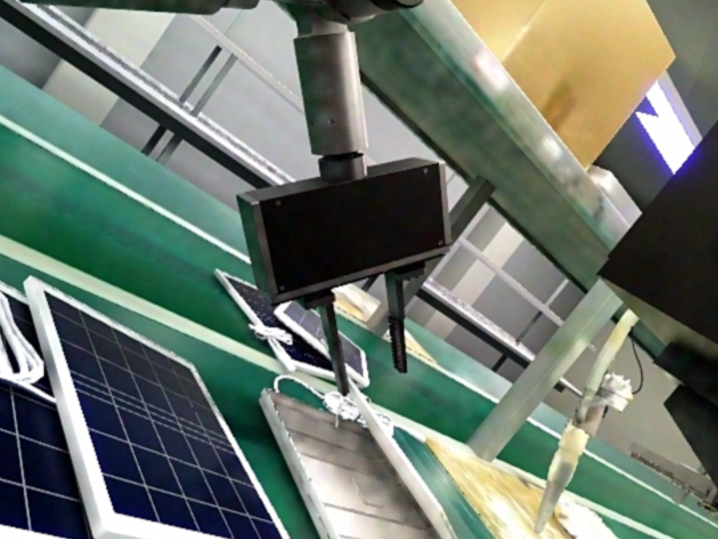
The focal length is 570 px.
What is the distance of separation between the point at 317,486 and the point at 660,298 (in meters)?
0.321

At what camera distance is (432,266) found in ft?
3.999

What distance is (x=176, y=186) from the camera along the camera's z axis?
1.214 m

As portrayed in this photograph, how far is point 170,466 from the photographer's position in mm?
340

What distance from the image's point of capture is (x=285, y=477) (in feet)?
1.542

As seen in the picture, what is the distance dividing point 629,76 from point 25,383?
773 mm

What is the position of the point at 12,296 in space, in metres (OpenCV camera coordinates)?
(-0.225, 0.018, 0.387)

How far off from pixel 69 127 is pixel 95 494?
0.953 metres

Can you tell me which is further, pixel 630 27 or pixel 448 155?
pixel 448 155

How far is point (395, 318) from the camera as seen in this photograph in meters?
0.499

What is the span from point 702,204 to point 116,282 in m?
0.531

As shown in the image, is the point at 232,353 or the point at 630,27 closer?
the point at 232,353

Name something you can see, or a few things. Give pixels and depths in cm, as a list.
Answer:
- green conveyor belt [144,253]: 72.8 cm
- solar panel [271,423]: 52.3 cm

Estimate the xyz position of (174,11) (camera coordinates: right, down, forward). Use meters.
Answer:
(-0.095, -0.134, 0.307)

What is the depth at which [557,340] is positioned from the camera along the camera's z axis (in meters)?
0.896

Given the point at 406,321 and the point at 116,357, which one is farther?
the point at 406,321

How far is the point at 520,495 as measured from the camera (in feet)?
2.847

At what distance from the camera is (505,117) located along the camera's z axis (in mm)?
665
